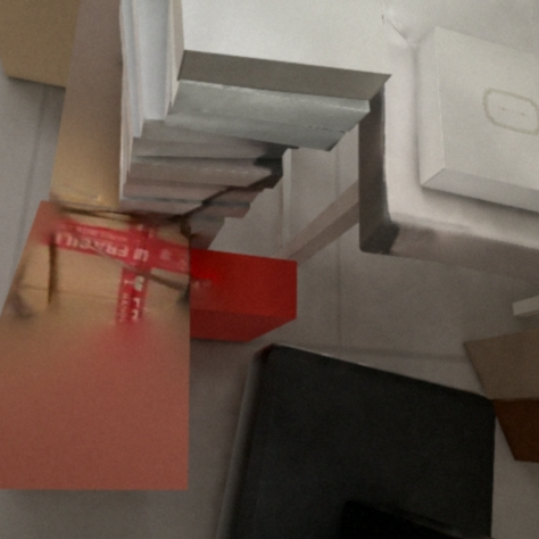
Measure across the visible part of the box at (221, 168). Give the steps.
True size ≈ 19.6 cm
Edges: (128, 160), (283, 174)
Apparent size = √((283 - 128)² + (174 - 160)²) = 156 px
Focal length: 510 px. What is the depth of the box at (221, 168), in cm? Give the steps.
Distance = focal length × true size / apparent size = 510 × 19.6 / 156 = 64.1 cm
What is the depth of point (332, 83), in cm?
47.6
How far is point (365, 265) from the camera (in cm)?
139.9
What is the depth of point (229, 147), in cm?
61.8
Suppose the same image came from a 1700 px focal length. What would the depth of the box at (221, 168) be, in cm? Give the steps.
Distance = focal length × true size / apparent size = 1700 × 19.6 / 156 = 213.6 cm
